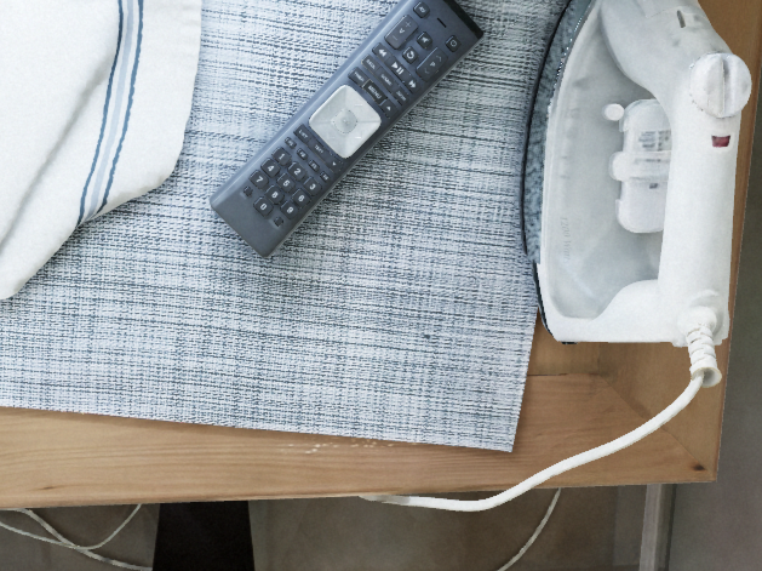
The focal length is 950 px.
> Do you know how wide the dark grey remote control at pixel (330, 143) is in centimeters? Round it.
About 5 cm
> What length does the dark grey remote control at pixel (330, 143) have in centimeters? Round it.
About 19 cm
